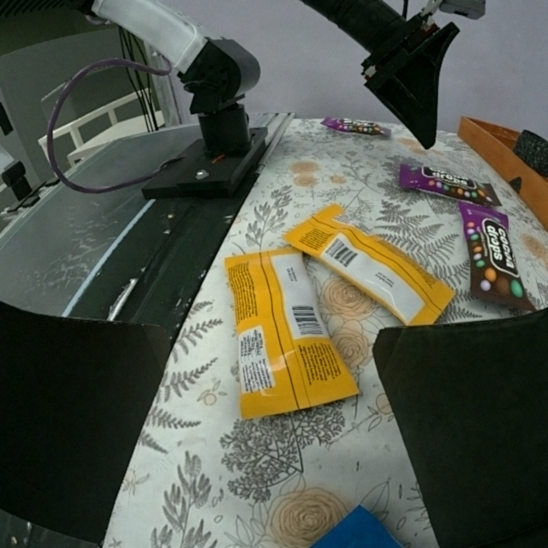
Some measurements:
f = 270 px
**Estimate, in the real 3D scene, the distance from the brown purple candy bag at <487, 229> to pixel <438, 305>.**
Around 11.2cm

**Which of these two is further from the camera: pixel <275, 126>, the brown wooden tray at <498, 145>?**
Pixel <275, 126>

**Is the yellow candy bag at <302, 374> farther from the camera than the brown purple candy bag at <487, 229>?**
No

**Where along the depth axis is pixel <438, 305>, counting from the camera?**
Around 15.9cm

